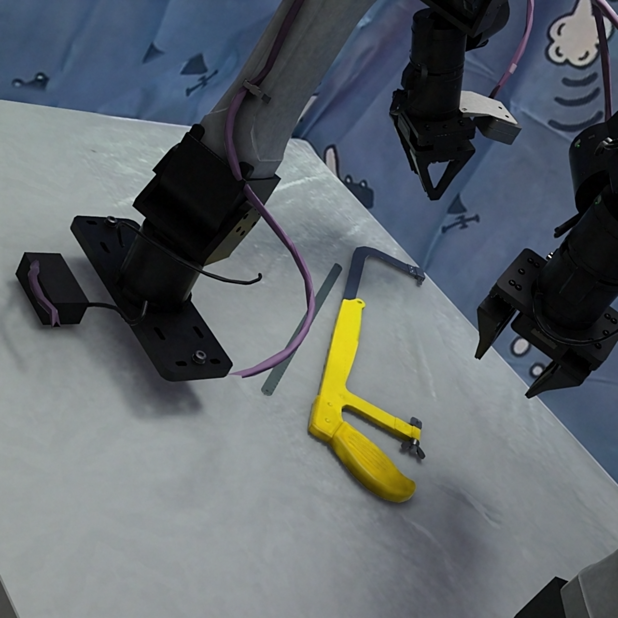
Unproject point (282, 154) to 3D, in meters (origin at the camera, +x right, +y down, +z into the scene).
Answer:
(-0.022, -0.126, 0.746)

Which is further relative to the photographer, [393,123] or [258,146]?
[393,123]

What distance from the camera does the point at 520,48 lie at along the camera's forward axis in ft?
3.350

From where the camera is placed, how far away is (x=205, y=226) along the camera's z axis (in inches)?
29.12

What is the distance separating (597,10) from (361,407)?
411mm

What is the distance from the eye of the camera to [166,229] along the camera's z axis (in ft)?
2.440

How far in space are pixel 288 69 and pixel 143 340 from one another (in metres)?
0.244

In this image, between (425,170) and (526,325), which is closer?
(526,325)

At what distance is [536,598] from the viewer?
53.0cm

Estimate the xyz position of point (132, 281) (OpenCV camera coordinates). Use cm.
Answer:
(-14.7, -2.3, 76.0)

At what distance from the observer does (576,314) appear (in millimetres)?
691

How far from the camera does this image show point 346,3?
2.178 feet

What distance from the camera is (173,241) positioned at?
2.460 feet

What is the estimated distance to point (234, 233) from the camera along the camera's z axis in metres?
0.743

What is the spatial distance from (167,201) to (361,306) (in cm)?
33.6

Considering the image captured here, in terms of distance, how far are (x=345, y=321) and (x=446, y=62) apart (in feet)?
0.959

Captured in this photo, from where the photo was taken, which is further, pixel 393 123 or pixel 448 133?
pixel 393 123
